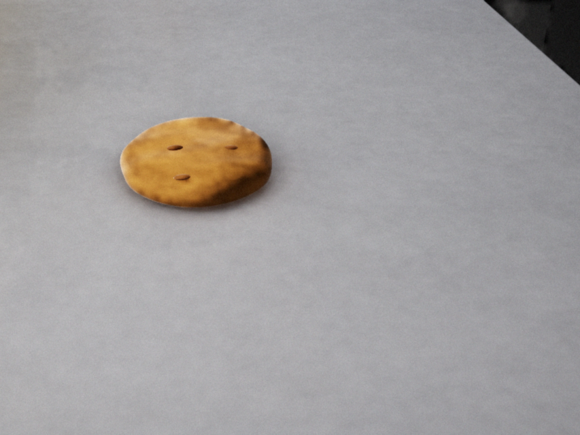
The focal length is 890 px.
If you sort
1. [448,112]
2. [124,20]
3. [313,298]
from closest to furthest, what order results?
[313,298] < [448,112] < [124,20]

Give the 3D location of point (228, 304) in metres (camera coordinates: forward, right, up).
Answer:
(0.204, -0.014, -0.020)

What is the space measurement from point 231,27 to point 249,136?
0.110 m

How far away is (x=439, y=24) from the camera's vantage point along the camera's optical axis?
35.8 cm

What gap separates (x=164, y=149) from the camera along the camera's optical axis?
0.810 ft

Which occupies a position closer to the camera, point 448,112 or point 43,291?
point 43,291

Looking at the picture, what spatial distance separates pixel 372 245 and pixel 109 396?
3.11 inches

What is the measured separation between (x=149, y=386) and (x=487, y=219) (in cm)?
10.3

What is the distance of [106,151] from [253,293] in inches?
3.21

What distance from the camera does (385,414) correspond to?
0.176 metres

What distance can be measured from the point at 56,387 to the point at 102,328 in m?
0.019

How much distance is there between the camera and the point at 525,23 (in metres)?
0.685

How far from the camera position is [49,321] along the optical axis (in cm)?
19.8

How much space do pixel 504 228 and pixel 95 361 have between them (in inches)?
4.34

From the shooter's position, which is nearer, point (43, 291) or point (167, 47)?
point (43, 291)

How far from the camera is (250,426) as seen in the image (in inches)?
6.78

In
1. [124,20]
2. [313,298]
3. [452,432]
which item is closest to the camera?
[452,432]

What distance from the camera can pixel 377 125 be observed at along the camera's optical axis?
0.924 ft

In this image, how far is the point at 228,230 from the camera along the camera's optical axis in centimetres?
22.9

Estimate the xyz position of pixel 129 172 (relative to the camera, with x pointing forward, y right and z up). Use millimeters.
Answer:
(242, -43, 12)

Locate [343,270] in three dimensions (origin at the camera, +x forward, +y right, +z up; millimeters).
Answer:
(216, 13, -13)

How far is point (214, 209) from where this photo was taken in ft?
0.780

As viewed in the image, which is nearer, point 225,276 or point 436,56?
point 225,276
